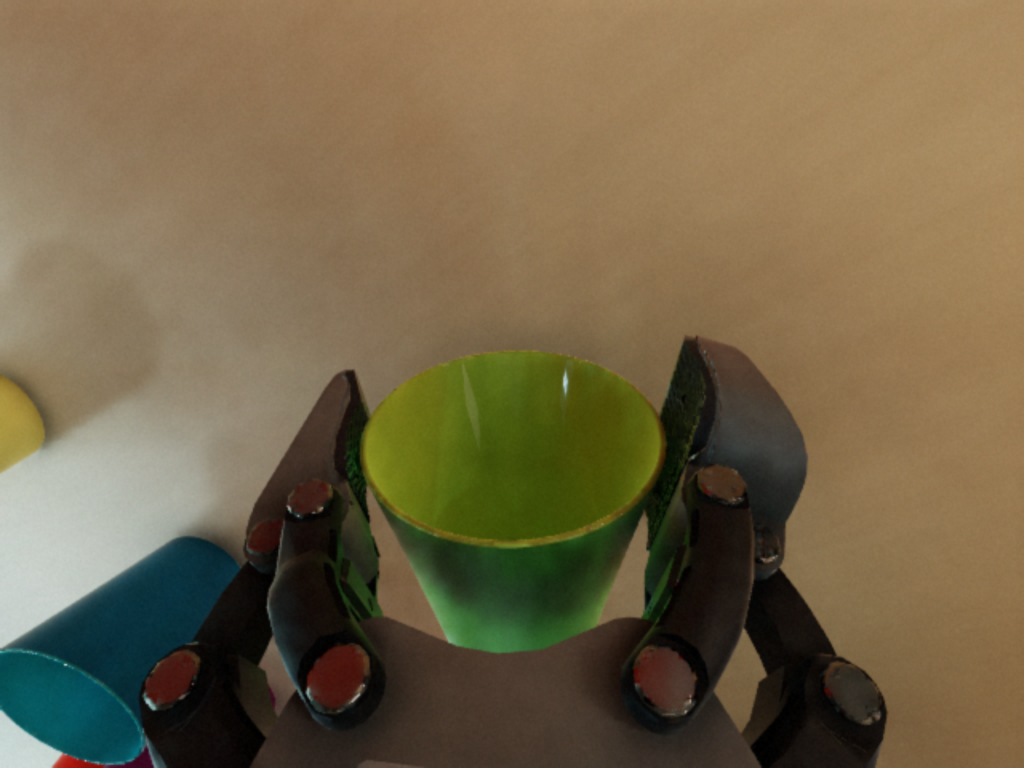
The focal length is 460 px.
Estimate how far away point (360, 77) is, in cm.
15.9
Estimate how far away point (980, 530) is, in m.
0.189
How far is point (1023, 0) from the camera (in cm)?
12.7
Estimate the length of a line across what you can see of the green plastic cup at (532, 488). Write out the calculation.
Real span ≈ 8.4 cm
Endpoints: (465, 356), (599, 617)
Span in the image = √((599 − 465)² + (617 − 356)²) = 293 px
